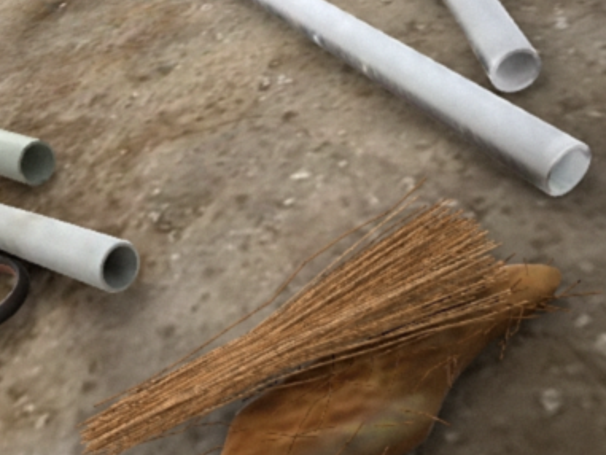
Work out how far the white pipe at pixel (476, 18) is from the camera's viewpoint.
approx. 25.1 cm
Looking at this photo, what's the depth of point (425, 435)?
approx. 15.8 cm
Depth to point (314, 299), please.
approx. 16.6 cm
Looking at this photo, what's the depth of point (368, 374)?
approx. 16.3 cm
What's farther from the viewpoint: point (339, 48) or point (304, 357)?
point (339, 48)
